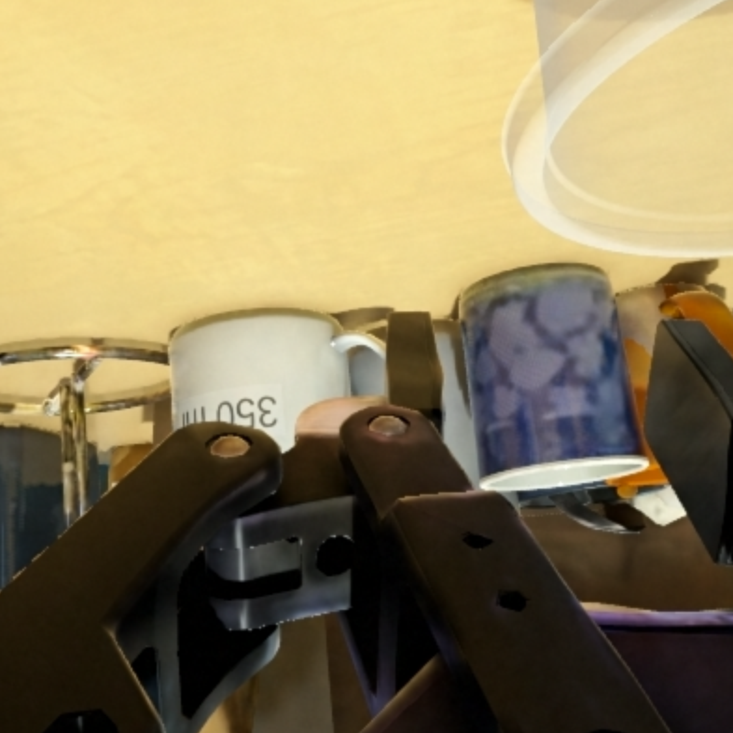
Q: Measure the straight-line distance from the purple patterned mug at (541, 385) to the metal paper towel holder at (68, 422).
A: I get 26.7cm.
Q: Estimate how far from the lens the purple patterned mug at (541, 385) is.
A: 46.5cm.
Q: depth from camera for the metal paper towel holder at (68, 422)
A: The metal paper towel holder at (68, 422) sits about 57.5cm away.
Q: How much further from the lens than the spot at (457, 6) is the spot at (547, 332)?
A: My estimate is 20.6cm.
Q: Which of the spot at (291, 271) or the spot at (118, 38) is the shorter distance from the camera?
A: The spot at (118, 38) is nearer the lens.
